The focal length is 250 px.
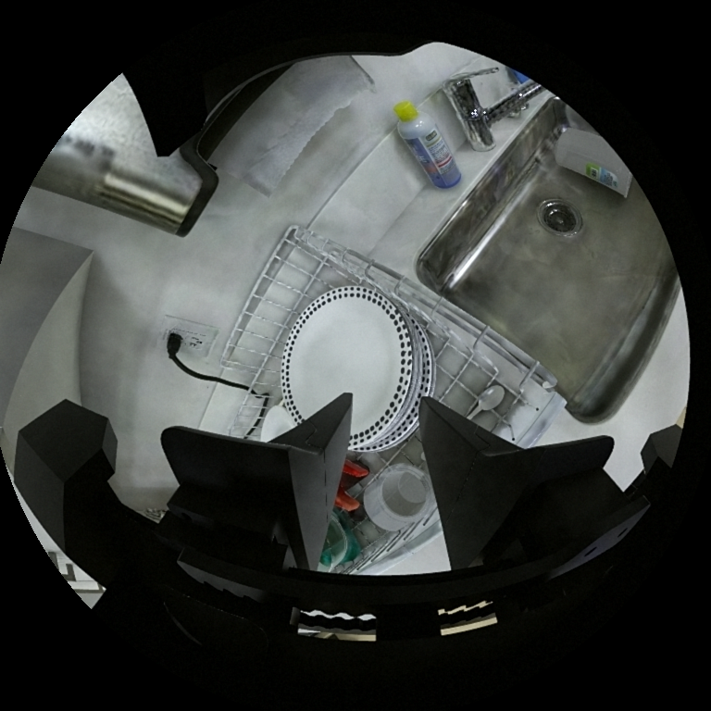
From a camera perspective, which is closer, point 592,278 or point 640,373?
point 640,373

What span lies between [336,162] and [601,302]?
21.96 inches

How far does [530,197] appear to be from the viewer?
42.1 cm

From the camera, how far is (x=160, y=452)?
0.529 meters

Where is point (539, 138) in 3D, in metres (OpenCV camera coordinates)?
(0.465, -0.549, 0.344)

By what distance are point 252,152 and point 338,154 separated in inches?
8.23

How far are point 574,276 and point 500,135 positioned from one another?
349 millimetres

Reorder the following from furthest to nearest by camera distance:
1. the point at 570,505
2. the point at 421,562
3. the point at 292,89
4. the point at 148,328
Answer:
1. the point at 148,328
2. the point at 421,562
3. the point at 292,89
4. the point at 570,505

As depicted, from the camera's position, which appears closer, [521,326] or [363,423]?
[363,423]

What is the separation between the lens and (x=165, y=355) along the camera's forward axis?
1.279 ft

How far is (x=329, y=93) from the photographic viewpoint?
16.7 centimetres

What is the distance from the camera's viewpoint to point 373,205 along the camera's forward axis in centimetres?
42.4

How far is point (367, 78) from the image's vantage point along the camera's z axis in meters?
0.164

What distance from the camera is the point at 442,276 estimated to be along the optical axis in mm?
511

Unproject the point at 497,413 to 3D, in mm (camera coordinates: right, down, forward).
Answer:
(199, 81, 309)

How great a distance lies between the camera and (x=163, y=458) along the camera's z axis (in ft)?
1.803

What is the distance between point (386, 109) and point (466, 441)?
1.687 ft
